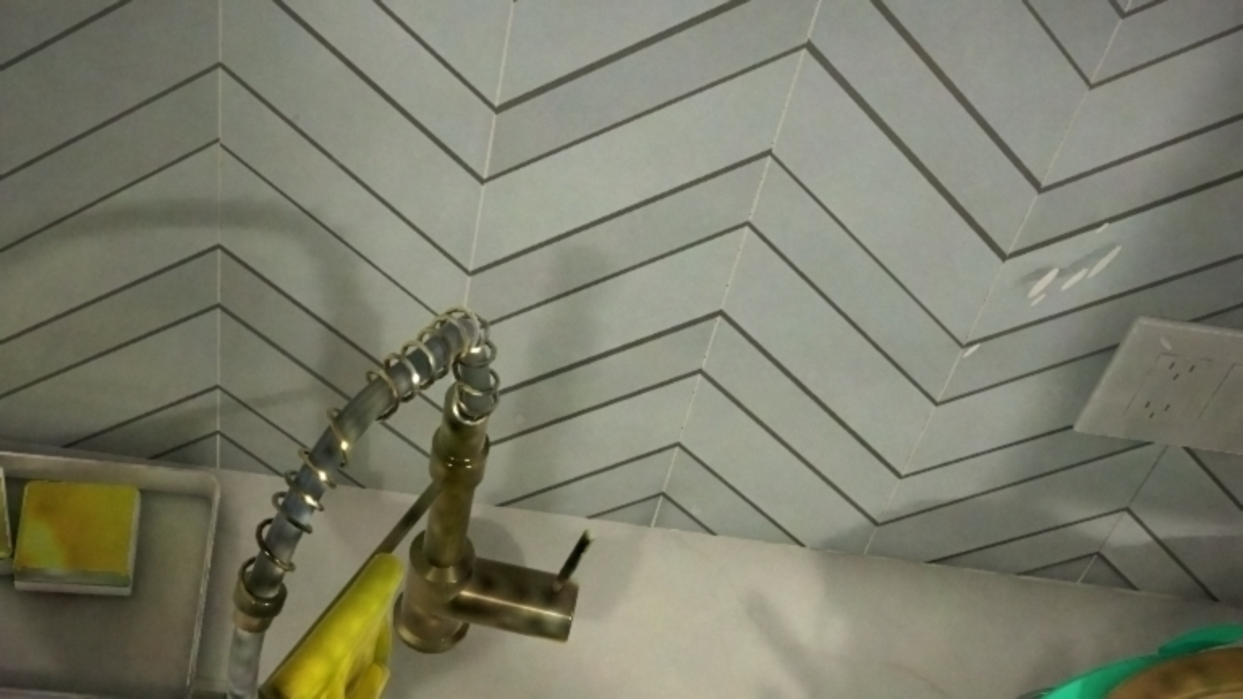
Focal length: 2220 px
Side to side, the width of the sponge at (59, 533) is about 0.07 metres.
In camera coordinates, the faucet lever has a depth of 1.36 metres.
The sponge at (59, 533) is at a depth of 1.41 metres.
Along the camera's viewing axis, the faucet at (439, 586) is 1.38 metres out.
